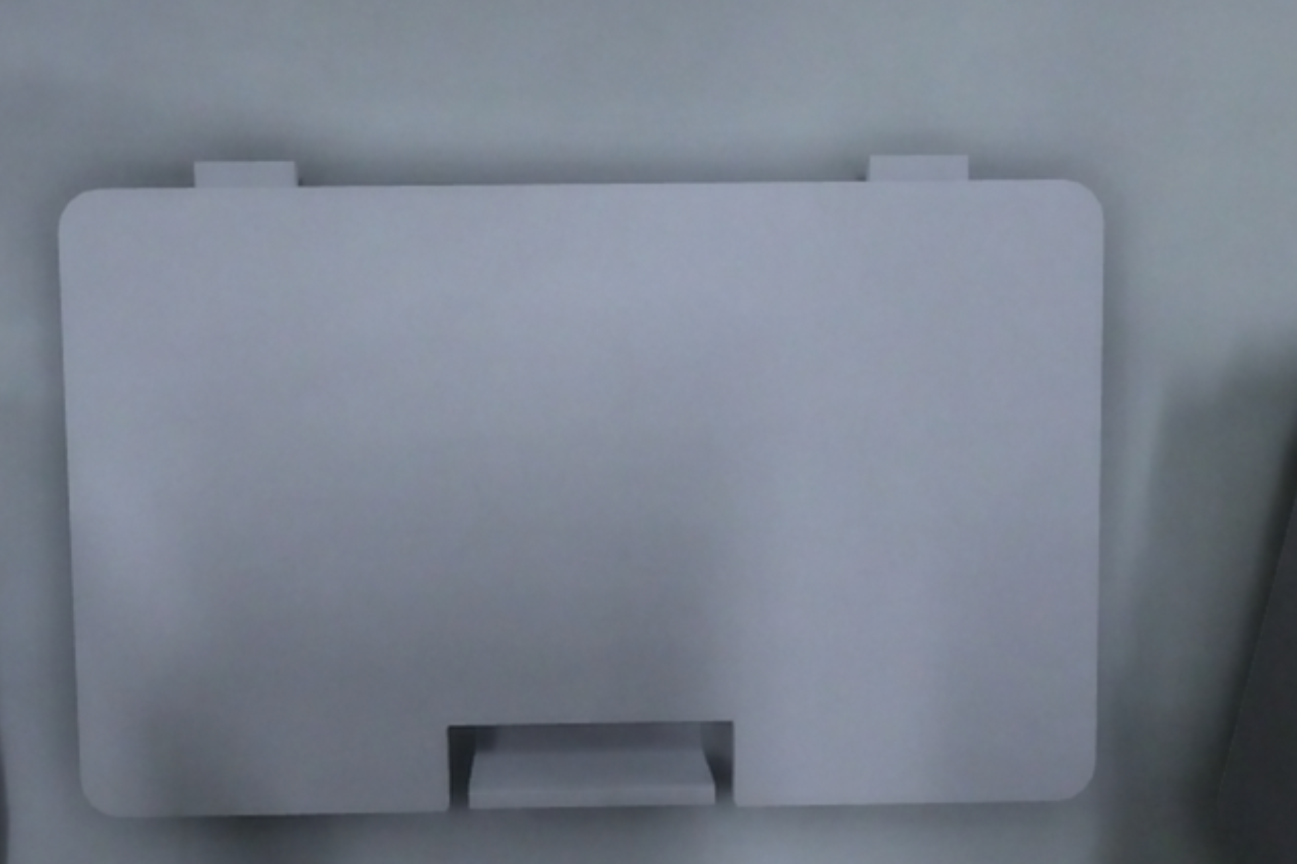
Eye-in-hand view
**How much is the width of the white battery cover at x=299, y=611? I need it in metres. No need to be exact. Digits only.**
0.03

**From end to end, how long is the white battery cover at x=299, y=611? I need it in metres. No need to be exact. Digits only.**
0.05

